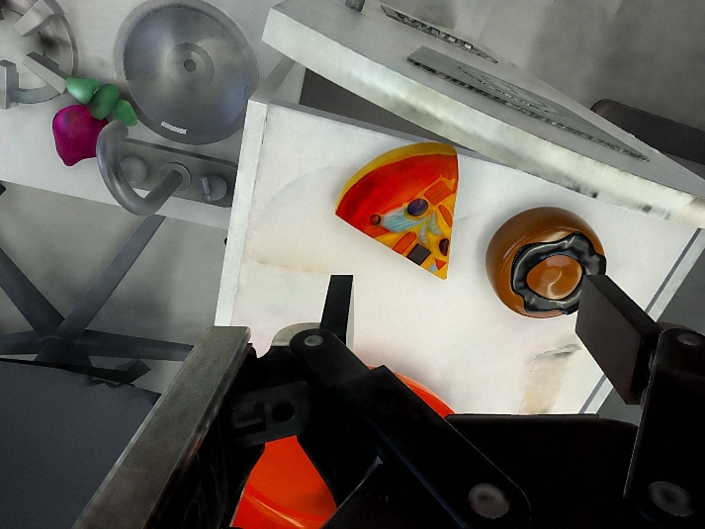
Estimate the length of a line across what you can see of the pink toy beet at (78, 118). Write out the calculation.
Real size ~ 9.3 cm
Edge pixels: (54, 139), (117, 87)
Apparent size = sqrt((117 - 54)**2 + (139 - 87)**2) = 82 px
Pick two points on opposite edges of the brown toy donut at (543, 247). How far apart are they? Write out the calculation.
Real size ~ 5.9 cm
Edge pixels: (508, 308), (578, 215)
Apparent size = sqrt((578 - 508)**2 + (308 - 215)**2) = 116 px
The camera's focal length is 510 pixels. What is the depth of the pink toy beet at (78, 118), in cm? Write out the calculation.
Depth = focal length * real size / apparent size = 510 * 9.3 / 82 = 57.8 cm
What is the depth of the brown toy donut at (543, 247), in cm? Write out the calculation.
Depth = focal length * real size / apparent size = 510 * 5.9 / 116 = 25.9 cm
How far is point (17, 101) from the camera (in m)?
0.577
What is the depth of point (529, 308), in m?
0.265
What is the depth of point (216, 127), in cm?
61.5
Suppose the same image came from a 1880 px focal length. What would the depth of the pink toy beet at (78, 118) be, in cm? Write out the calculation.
Depth = focal length * real size / apparent size = 1880 * 9.3 / 82 = 213.2 cm
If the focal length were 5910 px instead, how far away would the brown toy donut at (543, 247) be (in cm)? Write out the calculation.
Depth = focal length * real size / apparent size = 5910 * 5.9 / 116 = 300.6 cm
